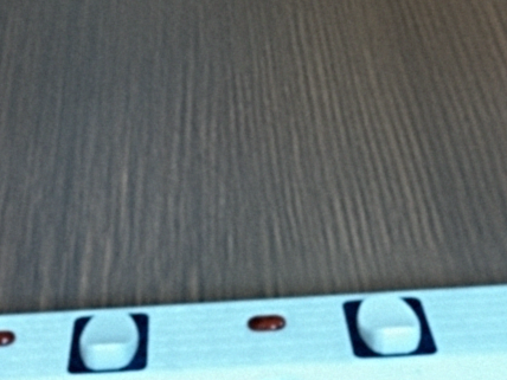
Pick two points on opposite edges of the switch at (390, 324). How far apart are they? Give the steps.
True size ≈ 1.1 cm
Endpoints: (357, 324), (419, 324)
Size in pixels = 419 - 357 = 62 px
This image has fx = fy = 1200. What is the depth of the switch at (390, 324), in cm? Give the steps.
Distance = focal length × true size / size in pixels = 1200 × 1.1 / 62 = 21.3 cm
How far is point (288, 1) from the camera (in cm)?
33.8
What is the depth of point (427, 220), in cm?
27.6
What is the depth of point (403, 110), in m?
0.302
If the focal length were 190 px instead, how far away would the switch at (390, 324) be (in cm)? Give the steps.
Distance = focal length × true size / size in pixels = 190 × 1.1 / 62 = 3.4 cm
